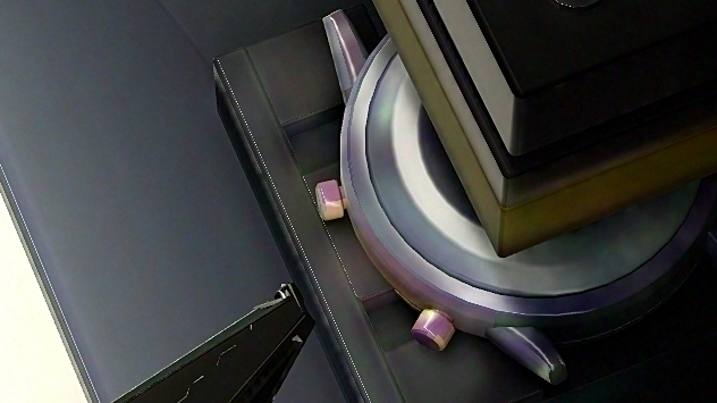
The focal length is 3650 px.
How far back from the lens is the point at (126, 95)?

50.0cm

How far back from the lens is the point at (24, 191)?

49.4cm

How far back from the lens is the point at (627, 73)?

38.4cm

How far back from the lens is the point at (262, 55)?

48.5cm

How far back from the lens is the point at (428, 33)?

41.0cm

